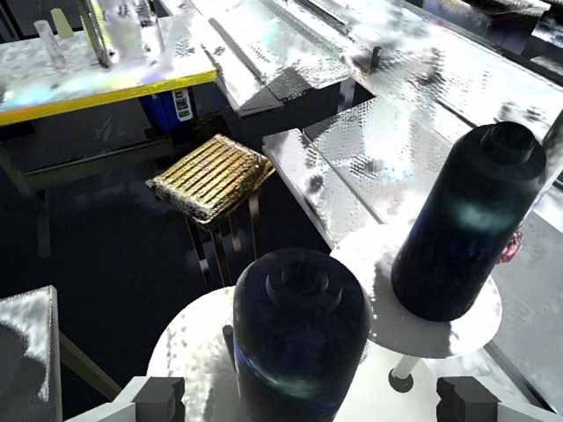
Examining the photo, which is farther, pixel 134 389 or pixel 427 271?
pixel 427 271

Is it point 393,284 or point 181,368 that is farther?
point 393,284

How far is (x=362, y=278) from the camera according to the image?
0.286m

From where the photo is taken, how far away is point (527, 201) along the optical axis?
176 mm

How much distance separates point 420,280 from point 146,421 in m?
0.192

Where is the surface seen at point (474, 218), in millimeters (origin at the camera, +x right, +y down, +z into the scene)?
(100, 4, 186)

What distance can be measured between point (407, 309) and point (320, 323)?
17.1 cm

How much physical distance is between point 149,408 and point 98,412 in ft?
0.040

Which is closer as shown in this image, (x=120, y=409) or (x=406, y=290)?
(x=120, y=409)

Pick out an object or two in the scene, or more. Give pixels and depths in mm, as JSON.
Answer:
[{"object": "dark cylinder", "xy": [299, 368], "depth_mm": 117}]

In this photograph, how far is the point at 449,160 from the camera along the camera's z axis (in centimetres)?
19.1

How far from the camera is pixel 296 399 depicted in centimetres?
13.8

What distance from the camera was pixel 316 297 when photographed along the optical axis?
0.113 m

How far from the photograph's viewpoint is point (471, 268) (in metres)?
0.212

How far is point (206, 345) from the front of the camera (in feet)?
0.817

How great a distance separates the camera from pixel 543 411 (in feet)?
0.291

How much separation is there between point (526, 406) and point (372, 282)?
192mm

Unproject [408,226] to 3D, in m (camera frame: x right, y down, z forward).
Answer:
(0.113, 0.014, 0.319)
